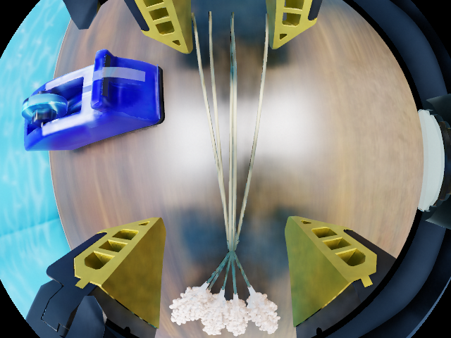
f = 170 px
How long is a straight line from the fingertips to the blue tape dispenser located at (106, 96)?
About 10.6 centimeters
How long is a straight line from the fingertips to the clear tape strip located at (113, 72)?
About 11.3 centimeters
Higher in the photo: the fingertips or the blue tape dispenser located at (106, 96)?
The blue tape dispenser located at (106, 96)
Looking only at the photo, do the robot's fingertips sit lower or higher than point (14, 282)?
Higher
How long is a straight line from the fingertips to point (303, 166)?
About 7.7 centimeters
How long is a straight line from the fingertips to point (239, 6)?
About 19.3 centimeters
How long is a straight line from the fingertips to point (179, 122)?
About 8.9 centimeters
